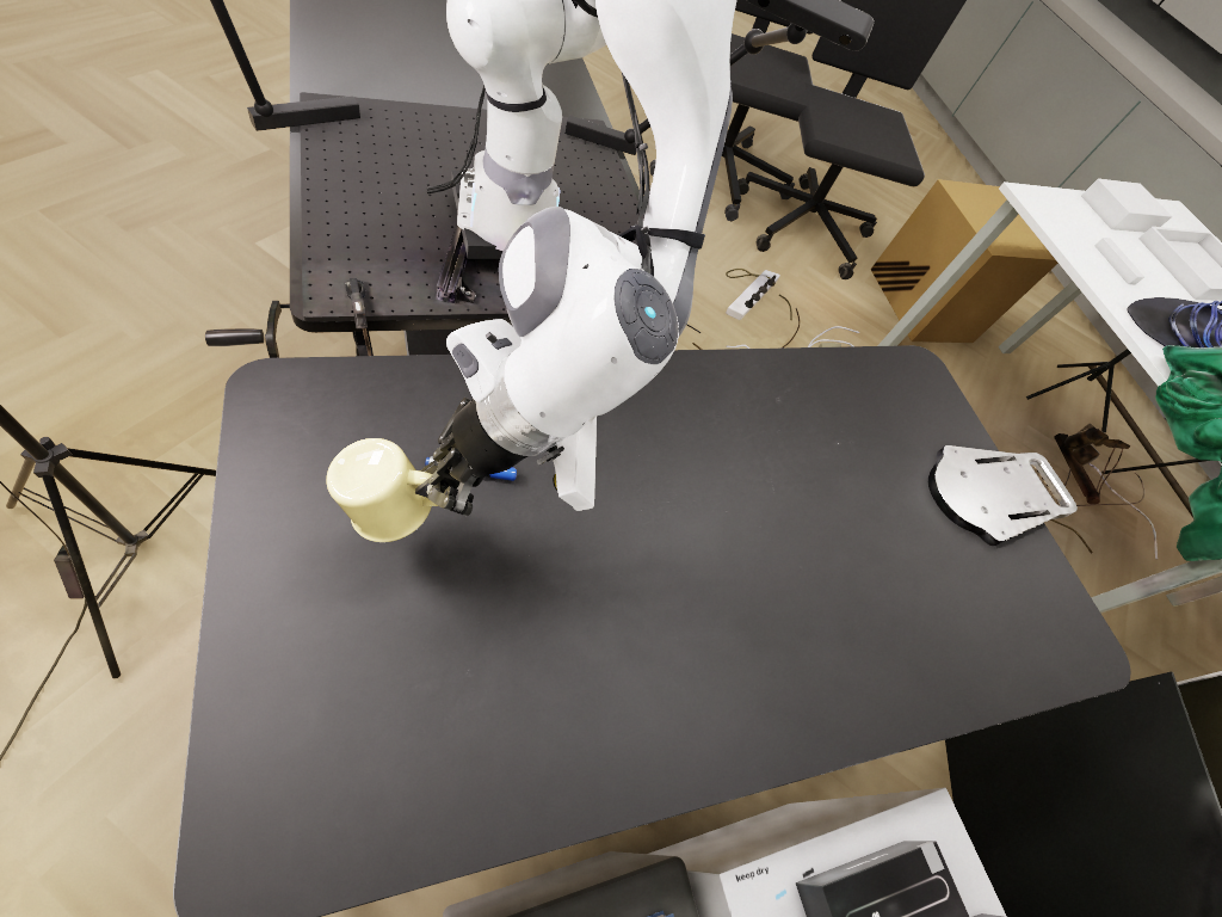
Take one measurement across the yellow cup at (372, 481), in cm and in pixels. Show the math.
True span ≈ 12.1 cm
Endpoints: (341, 450), (418, 527)
Span in the image = √((418 - 341)² + (527 - 450)²) = 109 px
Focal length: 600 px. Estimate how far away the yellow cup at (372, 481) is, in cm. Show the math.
Distance from the camera = focal length × true span / span in the image = 600 × 12.1 / 109 = 66.6 cm
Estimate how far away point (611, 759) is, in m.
0.70
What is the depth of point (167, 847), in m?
1.14
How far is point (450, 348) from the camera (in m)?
0.52
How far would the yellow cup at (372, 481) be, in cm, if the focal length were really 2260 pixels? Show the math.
Distance from the camera = focal length × true span / span in the image = 2260 × 12.1 / 109 = 250.9 cm
